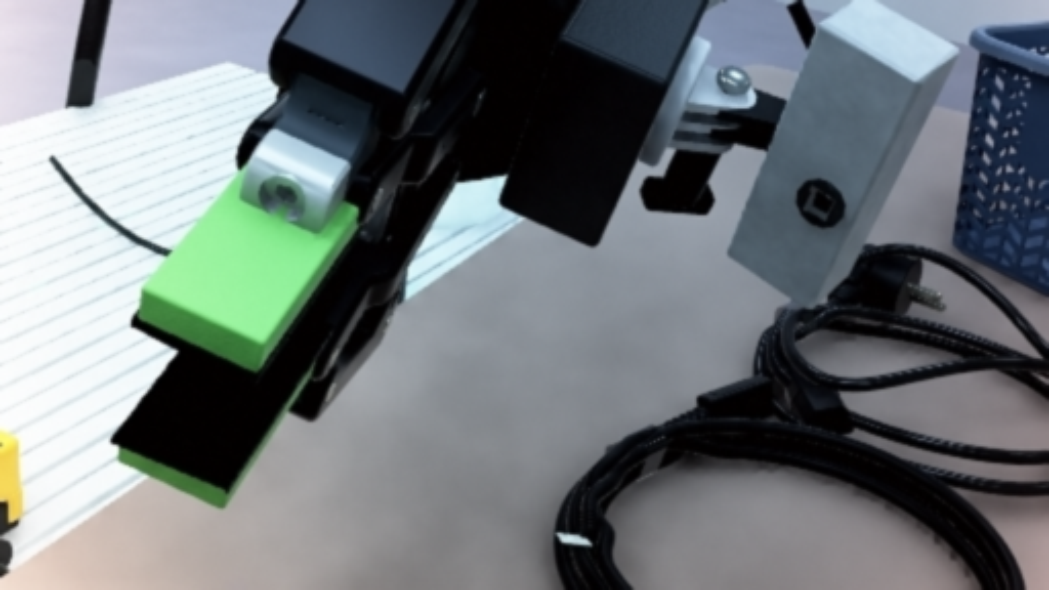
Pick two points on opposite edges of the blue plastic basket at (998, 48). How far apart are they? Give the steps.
Real size ≈ 14.4 cm
Edge pixels: (999, 24), (999, 274)
Size in the image = 274 - 24 = 250 px
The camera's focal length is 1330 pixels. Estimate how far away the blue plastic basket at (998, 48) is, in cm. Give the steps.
Depth = focal length · real size / size in the image = 1330 · 14.4 / 250 = 76.6 cm
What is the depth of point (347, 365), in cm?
31.1
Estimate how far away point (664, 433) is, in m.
0.531
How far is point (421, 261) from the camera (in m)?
1.011
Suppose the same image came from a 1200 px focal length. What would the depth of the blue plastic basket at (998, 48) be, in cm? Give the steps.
Depth = focal length · real size / size in the image = 1200 · 14.4 / 250 = 69.1 cm
